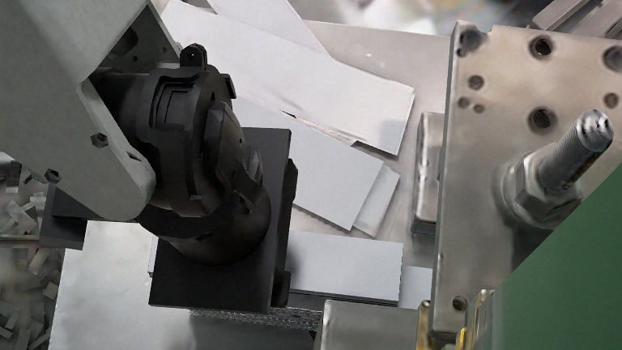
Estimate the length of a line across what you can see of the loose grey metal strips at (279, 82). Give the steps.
True span ≈ 5.1 cm
Edges: (271, 105), (294, 43)
Span in pixels = sqrt((294 - 271)^2 + (105 - 43)^2) = 66 px
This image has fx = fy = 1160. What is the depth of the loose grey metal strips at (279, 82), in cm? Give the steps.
Depth = focal length * true span / span in pixels = 1160 * 5.1 / 66 = 89.6 cm
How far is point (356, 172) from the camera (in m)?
0.82
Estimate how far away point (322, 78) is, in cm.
84.4
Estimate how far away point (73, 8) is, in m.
0.45
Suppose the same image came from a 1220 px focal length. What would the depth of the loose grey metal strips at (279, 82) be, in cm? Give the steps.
Depth = focal length * true span / span in pixels = 1220 * 5.1 / 66 = 94.3 cm
